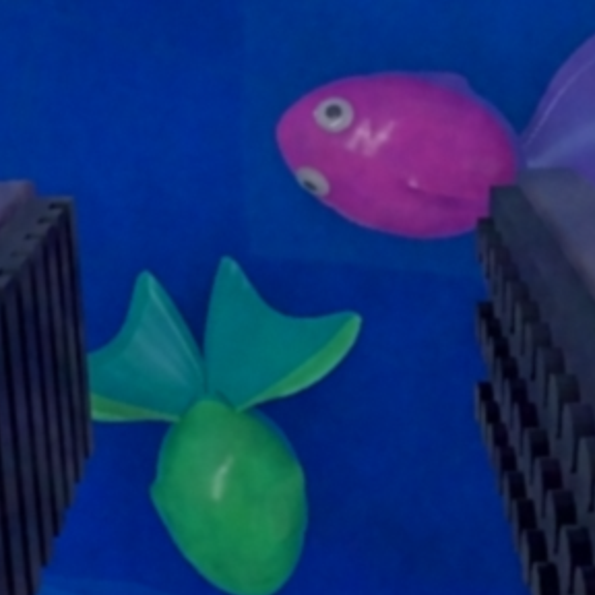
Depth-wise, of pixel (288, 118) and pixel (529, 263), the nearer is pixel (529, 263).
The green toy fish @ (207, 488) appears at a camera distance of 154 mm.
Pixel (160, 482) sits 159 mm from the camera.
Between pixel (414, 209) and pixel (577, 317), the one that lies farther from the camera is pixel (414, 209).
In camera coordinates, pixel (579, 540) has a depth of 64 mm.
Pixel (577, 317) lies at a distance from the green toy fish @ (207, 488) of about 91 mm.
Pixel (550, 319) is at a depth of 74 mm.
